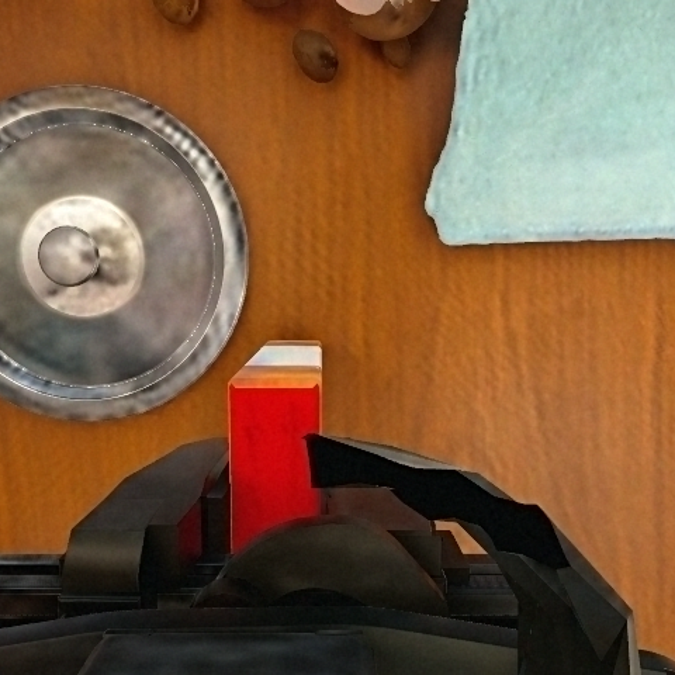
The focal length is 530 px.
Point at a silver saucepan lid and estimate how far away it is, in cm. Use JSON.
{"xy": [56, 196], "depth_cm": 16.1}
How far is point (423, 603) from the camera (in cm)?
6.5
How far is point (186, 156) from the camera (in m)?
0.159
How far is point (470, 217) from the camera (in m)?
0.156
